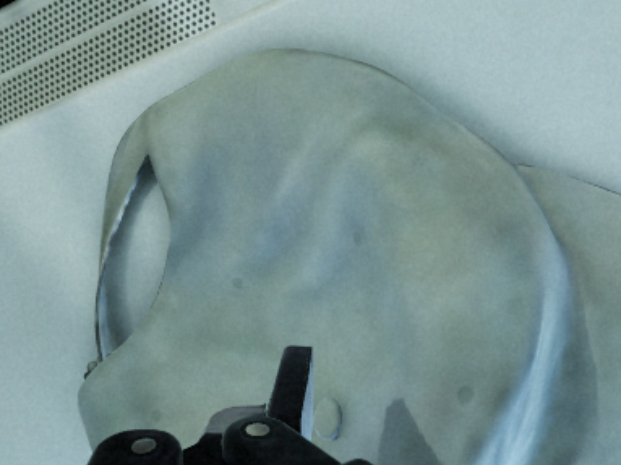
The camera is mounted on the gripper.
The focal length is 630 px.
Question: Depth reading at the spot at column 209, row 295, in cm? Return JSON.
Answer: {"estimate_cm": 26.3}

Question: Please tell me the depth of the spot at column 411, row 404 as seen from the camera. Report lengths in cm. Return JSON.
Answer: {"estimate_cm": 17.6}

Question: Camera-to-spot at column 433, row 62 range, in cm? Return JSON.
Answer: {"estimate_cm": 22.4}

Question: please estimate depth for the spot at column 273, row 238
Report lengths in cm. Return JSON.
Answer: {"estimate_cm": 24.4}

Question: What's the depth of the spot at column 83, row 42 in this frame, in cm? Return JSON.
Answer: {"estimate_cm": 45.0}

